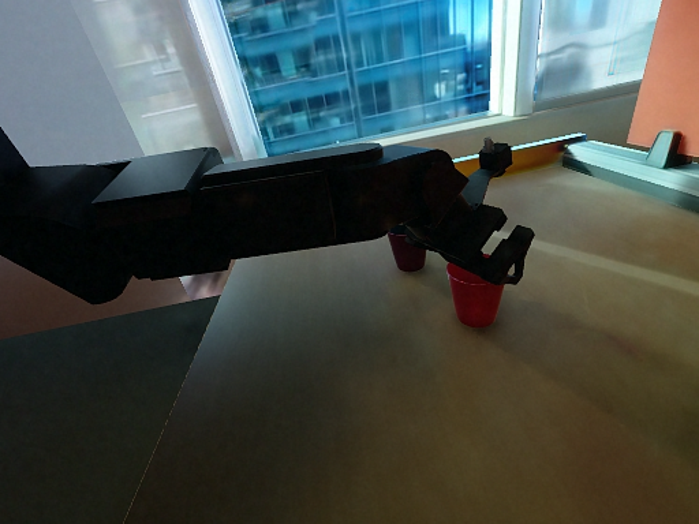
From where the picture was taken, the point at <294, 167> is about 26 centimeters away.
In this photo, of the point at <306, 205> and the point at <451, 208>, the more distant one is the point at <451, 208>.
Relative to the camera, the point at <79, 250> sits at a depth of 26 centimeters.
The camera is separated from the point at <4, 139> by 28 centimeters.
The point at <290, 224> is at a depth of 27 centimeters.
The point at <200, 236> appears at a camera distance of 26 centimeters.
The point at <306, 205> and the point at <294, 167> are 3 centimeters apart.
